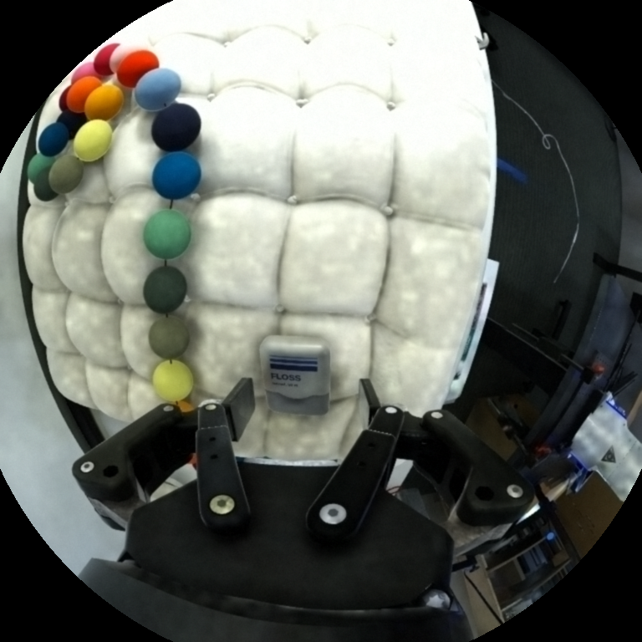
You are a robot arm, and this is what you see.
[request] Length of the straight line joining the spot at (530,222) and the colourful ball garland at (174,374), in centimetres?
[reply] 147.3
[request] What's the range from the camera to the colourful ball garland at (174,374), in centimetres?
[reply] 13.7
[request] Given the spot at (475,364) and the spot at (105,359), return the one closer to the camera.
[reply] spot at (105,359)
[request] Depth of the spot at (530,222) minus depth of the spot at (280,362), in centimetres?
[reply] 71.6
